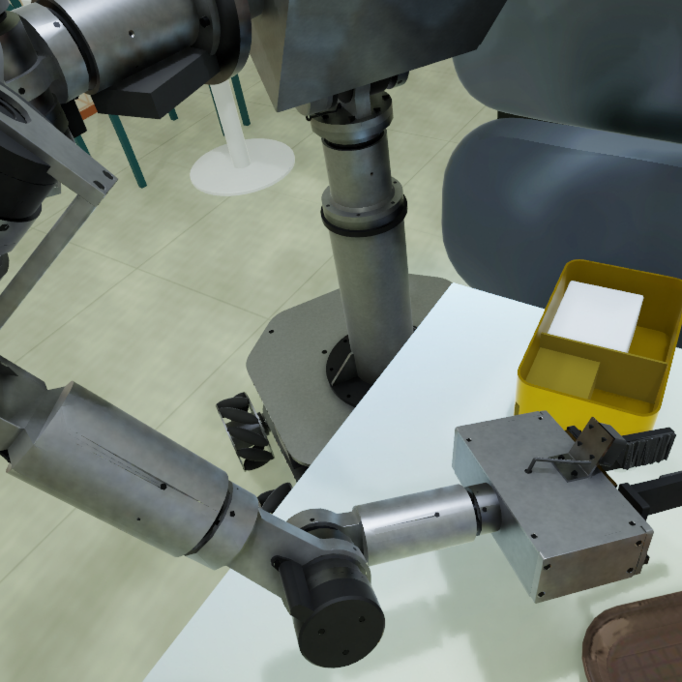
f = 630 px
the white block seen at [594, 323] depth:
69 centimeters
lens-to-pixel [48, 106] distance:
54 centimeters
depth at pixel [99, 107]:
61 centimeters
pixel [446, 218] camera depth:
117 centimeters
d(the white block seen at [594, 323], pixel [48, 106]):
57 centimeters
pixel [26, 167] distance from lens:
25 centimeters
